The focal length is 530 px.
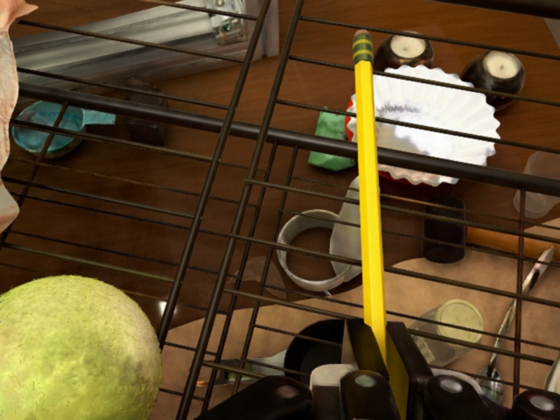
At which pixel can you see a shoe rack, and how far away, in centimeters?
(25, 90), 46.6 centimeters

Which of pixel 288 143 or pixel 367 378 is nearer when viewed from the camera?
pixel 367 378

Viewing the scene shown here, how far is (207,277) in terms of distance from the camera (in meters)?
0.546

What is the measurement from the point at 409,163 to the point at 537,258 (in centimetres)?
21.1

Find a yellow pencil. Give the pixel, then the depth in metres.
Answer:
(373,292), 0.161 metres

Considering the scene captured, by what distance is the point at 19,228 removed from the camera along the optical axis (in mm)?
568

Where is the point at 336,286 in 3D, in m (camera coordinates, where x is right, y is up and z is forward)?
(0.057, -0.077, 0.530)

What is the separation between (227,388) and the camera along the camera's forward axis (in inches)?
19.29

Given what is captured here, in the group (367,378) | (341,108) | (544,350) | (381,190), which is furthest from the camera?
(341,108)

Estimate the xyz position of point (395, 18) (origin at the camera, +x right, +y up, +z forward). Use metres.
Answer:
(0.155, 0.258, 0.708)

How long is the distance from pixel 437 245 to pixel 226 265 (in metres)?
0.349

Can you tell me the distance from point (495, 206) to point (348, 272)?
7.80 inches

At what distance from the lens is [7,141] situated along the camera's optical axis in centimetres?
19.4

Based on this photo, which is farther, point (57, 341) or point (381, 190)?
point (381, 190)

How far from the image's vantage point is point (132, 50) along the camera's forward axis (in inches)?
24.91

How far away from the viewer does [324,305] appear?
52.6cm

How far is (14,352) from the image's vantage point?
0.145 m

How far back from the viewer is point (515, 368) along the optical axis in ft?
1.205

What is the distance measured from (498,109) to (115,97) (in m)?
0.462
